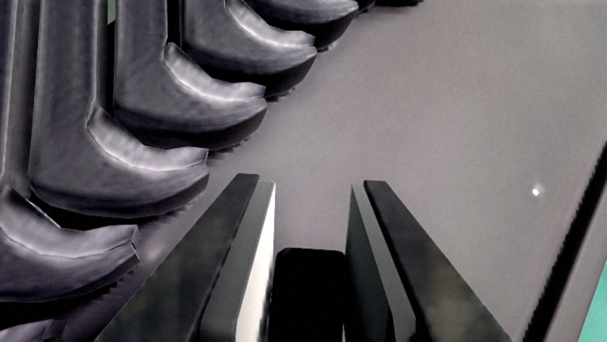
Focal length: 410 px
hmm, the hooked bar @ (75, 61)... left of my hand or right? Left.
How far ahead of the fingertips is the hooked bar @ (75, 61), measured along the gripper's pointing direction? 2.9 centimeters.
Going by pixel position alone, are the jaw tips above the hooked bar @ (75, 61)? No.
